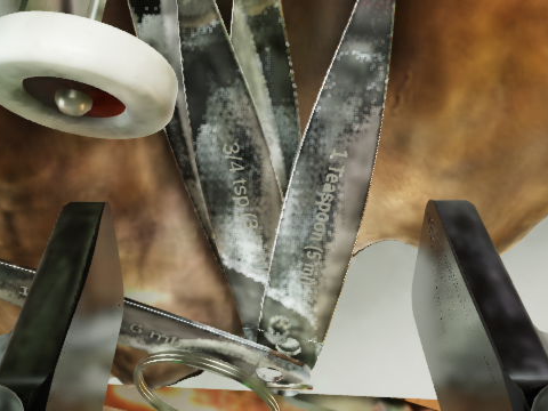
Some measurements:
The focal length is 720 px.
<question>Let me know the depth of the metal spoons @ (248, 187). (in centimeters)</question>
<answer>12.2</answer>
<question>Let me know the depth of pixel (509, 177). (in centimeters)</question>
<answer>12.6</answer>
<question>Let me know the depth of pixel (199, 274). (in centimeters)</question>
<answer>14.6</answer>
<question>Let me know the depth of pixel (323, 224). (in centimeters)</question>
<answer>12.4</answer>
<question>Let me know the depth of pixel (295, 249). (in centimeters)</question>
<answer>12.8</answer>
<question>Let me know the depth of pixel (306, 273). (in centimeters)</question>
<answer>13.1</answer>
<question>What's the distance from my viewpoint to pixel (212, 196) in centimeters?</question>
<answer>12.4</answer>
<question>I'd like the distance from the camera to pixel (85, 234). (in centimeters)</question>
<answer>9.8</answer>
